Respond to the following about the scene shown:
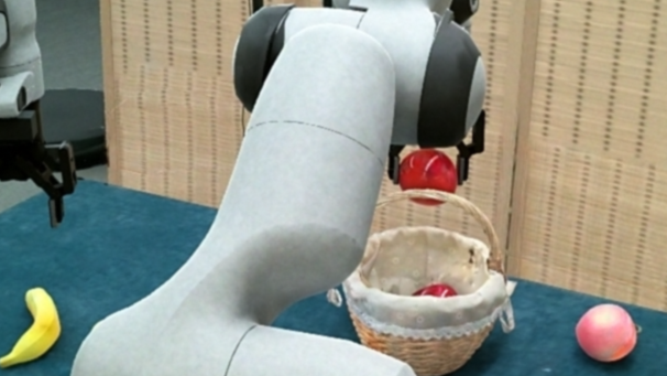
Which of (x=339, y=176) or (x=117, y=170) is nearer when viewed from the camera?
(x=339, y=176)

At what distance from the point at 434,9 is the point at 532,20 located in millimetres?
1155

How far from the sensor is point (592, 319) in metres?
1.465

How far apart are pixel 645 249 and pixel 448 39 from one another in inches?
51.69

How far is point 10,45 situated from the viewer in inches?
49.26

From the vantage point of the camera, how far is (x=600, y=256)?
219.5 cm

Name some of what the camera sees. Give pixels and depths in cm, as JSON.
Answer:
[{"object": "long yellow fruit", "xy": [44, 305], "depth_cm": 153.8}, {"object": "basket", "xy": [440, 340], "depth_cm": 139.6}, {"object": "pink peach", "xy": [594, 335], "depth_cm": 145.6}]

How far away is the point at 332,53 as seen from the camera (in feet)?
2.769

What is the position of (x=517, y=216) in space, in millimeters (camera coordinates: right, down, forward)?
(370, 57, 2276)

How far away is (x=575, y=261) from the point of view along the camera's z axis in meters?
2.232

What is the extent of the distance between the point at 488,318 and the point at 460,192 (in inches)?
36.77

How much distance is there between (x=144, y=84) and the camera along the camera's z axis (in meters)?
2.593

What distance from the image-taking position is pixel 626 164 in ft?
6.910

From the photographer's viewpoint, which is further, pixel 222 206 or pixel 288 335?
pixel 222 206

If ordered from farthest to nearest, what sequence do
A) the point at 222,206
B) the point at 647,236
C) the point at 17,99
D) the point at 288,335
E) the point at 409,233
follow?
the point at 647,236
the point at 409,233
the point at 17,99
the point at 222,206
the point at 288,335

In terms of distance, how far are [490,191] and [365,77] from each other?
58.44 inches

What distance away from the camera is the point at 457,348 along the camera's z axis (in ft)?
4.647

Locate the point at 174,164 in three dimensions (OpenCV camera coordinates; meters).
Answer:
(-0.367, -0.053, 2.618)
